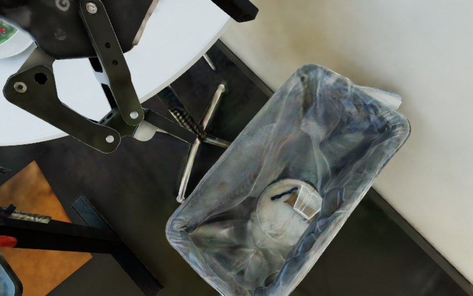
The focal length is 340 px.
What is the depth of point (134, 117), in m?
0.190
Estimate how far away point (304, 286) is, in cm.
130.6
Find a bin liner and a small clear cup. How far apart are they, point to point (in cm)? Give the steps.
Bin liner: at (348, 123), depth ≈ 75.5 cm
Small clear cup: at (307, 209), depth ≈ 97.3 cm
Difference across the image ≈ 23.9 cm
Depth difference = 97.3 − 75.5 = 21.8 cm
Straight-line distance = √(difference across the image² + depth difference²) = √(23.9² + 21.8²) = 32.3 cm
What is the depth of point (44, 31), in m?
0.161
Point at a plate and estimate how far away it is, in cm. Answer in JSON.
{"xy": [274, 224], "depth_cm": 103.7}
